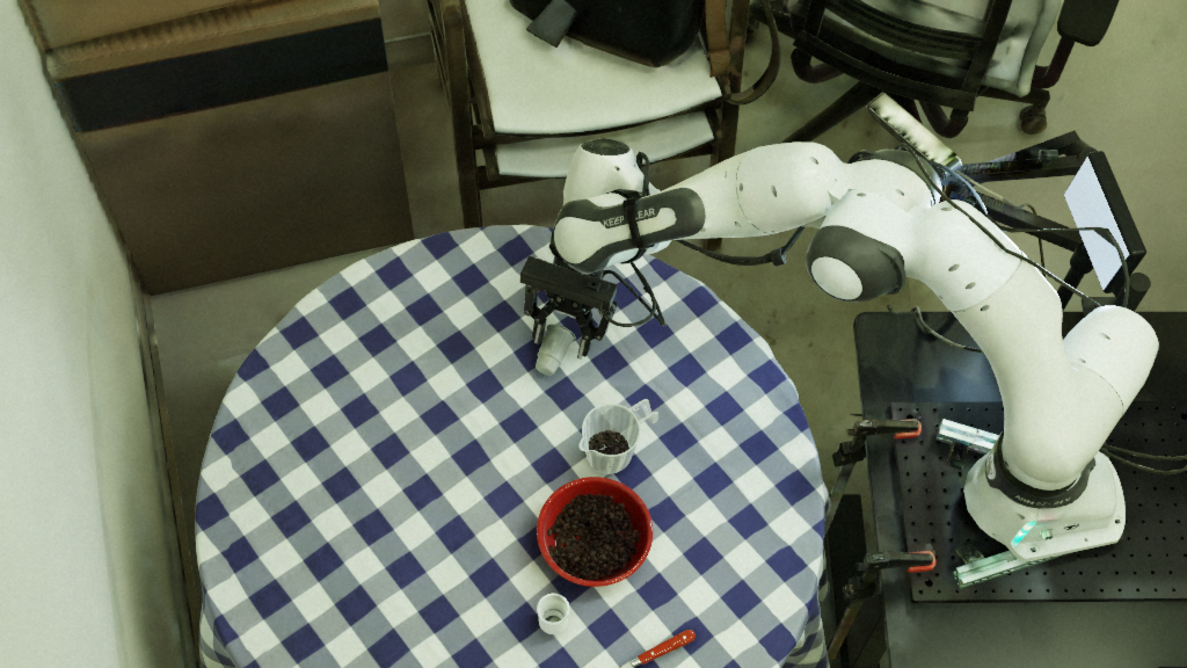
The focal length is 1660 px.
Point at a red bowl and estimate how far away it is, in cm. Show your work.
Position in the image: (594, 485)
Edge pixels: (536, 531), (652, 531)
Size in pixels = 652 - 536 = 116 px
Real size: about 16.2 cm
Distance from the camera = focal length * real size / size in pixels = 1660 * 16.2 / 116 = 231.8 cm
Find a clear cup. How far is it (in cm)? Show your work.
Position in the image: (630, 430)
Edge pixels: (588, 412), (636, 444)
Size in pixels = sqrt((636 - 588)^2 + (444 - 412)^2) = 58 px
Real size: about 8.5 cm
Distance from the camera = focal length * real size / size in pixels = 1660 * 8.5 / 58 = 243.3 cm
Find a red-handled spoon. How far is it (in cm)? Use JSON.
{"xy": [677, 641], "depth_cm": 230.2}
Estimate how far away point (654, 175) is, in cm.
355.9
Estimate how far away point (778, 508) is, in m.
2.411
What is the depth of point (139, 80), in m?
2.807
